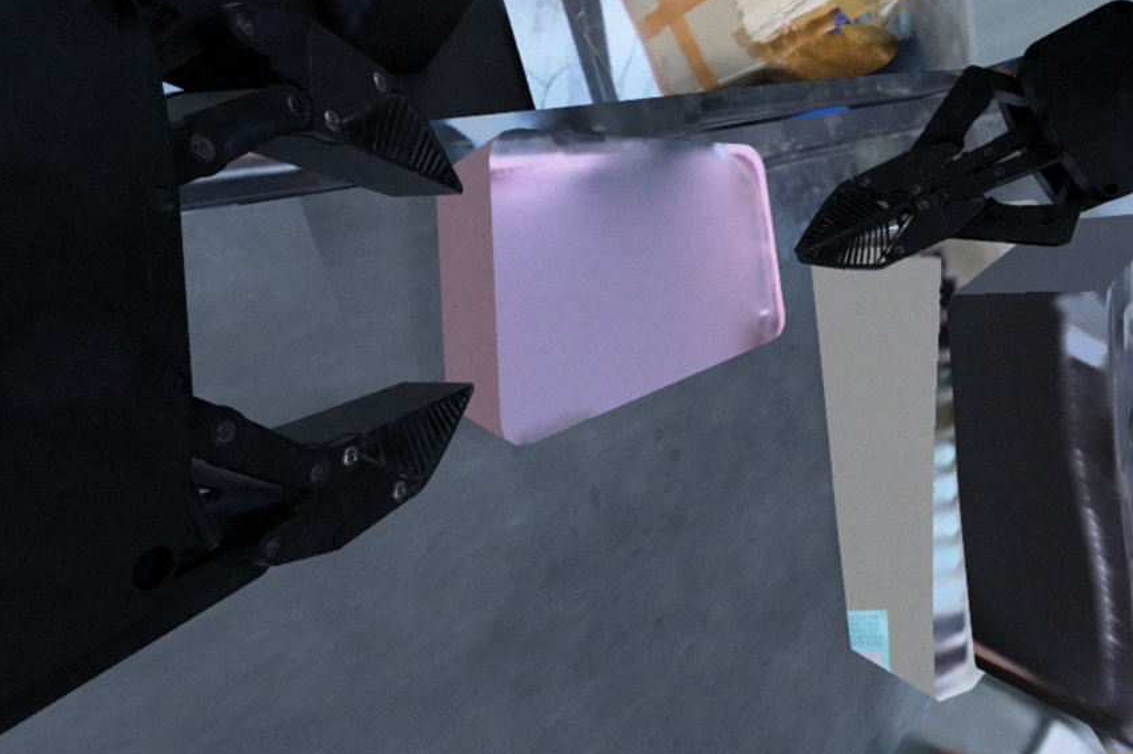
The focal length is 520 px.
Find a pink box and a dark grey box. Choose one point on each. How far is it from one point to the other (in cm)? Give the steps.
Pink box: at (461, 208), depth ≈ 22.1 cm
Dark grey box: at (1045, 496), depth ≈ 34.6 cm
Offset in the image plane ≈ 38.2 cm
Depth offset = 34.6 − 22.1 = 12.5 cm
Total distance = √(offset in the image plane² + depth offset²) = √(38.2² + 12.5²) = 40.2 cm
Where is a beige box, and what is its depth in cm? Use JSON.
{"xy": [871, 335], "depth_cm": 39.6}
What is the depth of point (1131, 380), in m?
0.327
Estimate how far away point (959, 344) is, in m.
0.365
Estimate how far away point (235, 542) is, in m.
0.099
